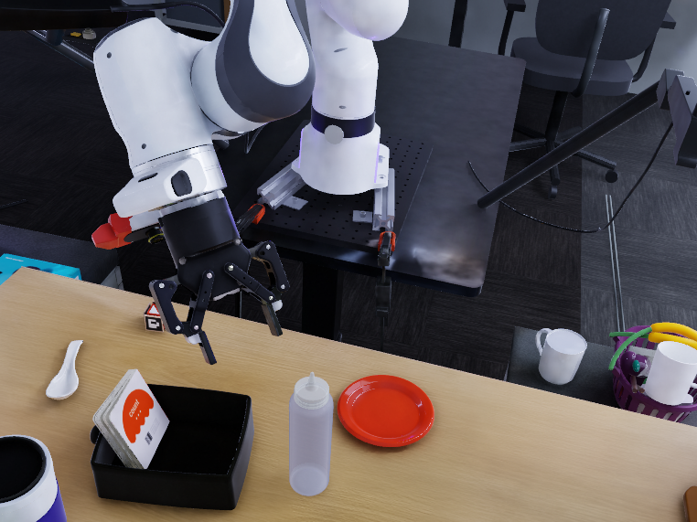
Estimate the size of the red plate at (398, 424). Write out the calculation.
True size ≈ 13.7 cm
Edge pixels: (337, 410), (434, 410)
Size in pixels = 434 − 337 = 97 px
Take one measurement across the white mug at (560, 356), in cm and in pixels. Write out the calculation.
True size ≈ 10.0 cm
Edge pixels: (559, 384), (561, 329)
Size in pixels = √((561 − 559)² + (384 − 329)²) = 55 px
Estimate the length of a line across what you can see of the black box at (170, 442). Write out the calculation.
True size ≈ 15.4 cm
Edge pixels: (164, 505), (176, 385)
Size in pixels = √((176 − 164)² + (505 − 385)²) = 121 px
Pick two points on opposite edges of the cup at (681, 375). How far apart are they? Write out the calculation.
True size ≈ 9.9 cm
Edge pixels: (672, 404), (691, 347)
Size in pixels = √((691 − 672)² + (404 − 347)²) = 60 px
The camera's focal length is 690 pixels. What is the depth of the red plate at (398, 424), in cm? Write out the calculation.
Distance = focal length × true size ÷ size in pixels = 690 × 13.7 ÷ 97 = 97.5 cm
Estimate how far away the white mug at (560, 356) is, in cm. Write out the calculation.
Distance = focal length × true size ÷ size in pixels = 690 × 10.0 ÷ 55 = 125.5 cm
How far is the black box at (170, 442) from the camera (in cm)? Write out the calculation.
Distance = focal length × true size ÷ size in pixels = 690 × 15.4 ÷ 121 = 87.8 cm
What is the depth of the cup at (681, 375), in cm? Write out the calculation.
Distance = focal length × true size ÷ size in pixels = 690 × 9.9 ÷ 60 = 113.8 cm
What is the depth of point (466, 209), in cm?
138.1
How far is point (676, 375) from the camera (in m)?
1.09
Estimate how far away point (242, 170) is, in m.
1.41
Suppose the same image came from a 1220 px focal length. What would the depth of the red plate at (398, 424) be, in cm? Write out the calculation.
Distance = focal length × true size ÷ size in pixels = 1220 × 13.7 ÷ 97 = 172.3 cm
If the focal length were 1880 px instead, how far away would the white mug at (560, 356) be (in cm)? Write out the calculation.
Distance = focal length × true size ÷ size in pixels = 1880 × 10.0 ÷ 55 = 341.8 cm
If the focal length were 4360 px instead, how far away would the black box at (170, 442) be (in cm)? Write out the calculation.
Distance = focal length × true size ÷ size in pixels = 4360 × 15.4 ÷ 121 = 554.9 cm
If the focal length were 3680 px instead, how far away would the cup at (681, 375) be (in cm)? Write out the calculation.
Distance = focal length × true size ÷ size in pixels = 3680 × 9.9 ÷ 60 = 607.2 cm
